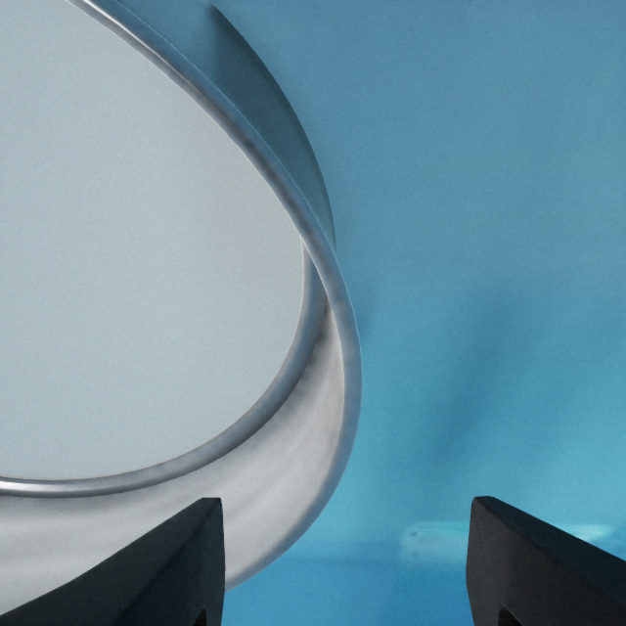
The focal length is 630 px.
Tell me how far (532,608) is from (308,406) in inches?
3.02

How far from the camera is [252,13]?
0.10 meters

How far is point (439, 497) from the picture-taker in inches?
7.02

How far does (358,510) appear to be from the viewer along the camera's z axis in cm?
18.1

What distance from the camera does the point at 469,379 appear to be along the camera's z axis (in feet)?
0.49

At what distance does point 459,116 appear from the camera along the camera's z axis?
0.368ft

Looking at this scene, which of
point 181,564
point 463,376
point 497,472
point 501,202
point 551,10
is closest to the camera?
point 181,564

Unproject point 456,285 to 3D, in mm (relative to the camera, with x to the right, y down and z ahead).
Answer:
(31, -6, 134)

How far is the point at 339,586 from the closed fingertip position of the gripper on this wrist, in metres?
0.11

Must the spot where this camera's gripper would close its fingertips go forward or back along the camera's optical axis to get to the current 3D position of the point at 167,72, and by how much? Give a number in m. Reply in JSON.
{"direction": "back", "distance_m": 0.019}

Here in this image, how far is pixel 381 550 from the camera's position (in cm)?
19.0

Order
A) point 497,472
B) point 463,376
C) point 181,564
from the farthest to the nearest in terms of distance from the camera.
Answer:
point 497,472 > point 463,376 > point 181,564

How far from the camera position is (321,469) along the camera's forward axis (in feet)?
0.38

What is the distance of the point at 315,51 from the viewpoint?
10.5cm

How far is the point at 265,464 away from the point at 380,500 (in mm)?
49

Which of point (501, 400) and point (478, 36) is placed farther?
point (501, 400)

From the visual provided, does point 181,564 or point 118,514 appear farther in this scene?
point 118,514

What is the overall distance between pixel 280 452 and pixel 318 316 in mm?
33

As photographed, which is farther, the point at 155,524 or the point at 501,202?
the point at 155,524

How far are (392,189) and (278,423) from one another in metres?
0.06

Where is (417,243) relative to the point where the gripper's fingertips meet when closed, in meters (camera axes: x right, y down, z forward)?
(0.017, -0.046, 0.040)

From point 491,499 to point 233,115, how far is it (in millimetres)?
58

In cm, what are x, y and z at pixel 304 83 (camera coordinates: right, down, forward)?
(-0.1, -4.0, 10.8)

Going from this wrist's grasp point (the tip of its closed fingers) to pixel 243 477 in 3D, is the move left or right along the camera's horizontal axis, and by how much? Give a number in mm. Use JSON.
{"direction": "left", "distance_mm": 21}

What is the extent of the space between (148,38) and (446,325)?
94 mm

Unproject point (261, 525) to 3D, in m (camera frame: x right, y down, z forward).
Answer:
(-0.011, 0.045, 0.133)

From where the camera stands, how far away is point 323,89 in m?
0.11
